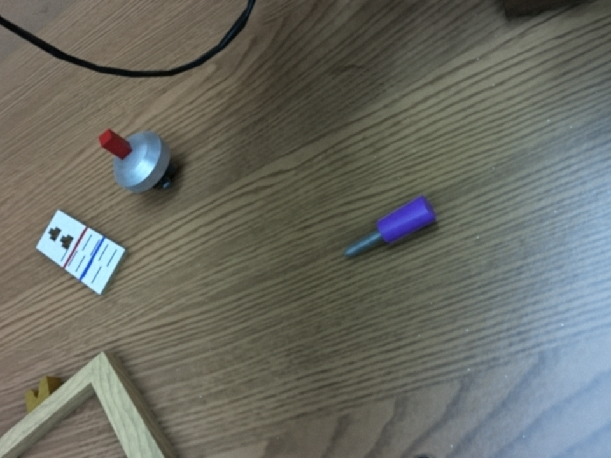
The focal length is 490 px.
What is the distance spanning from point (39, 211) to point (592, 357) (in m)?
0.425

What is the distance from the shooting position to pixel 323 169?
0.294 meters

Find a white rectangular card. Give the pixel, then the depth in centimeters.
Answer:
(86, 248), 36.5 centimeters

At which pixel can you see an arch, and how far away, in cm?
[118, 401], 28.4 cm

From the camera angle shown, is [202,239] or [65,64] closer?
[202,239]

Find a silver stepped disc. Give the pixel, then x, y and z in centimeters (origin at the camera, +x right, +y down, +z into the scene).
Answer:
(140, 175), at (-11.1, -3.6, 32.3)

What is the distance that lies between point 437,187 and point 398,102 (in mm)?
63

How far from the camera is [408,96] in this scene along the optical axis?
285 millimetres

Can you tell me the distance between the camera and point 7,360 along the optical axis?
36.8cm

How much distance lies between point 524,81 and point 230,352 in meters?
0.214

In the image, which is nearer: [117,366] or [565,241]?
[565,241]

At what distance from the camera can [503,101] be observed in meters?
0.256

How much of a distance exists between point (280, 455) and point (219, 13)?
0.343 metres

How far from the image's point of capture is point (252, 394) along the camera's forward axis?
25.9 cm

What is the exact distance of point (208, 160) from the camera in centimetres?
34.5

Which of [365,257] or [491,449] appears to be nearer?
[491,449]

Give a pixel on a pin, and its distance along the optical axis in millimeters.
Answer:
(395,228), 242 millimeters

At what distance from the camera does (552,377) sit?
0.657 ft

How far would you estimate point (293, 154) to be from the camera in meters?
0.310

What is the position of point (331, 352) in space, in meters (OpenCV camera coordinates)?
(0.013, 0.063, 0.247)

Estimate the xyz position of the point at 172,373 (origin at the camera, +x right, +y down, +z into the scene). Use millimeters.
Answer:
(-80, 87, 289)
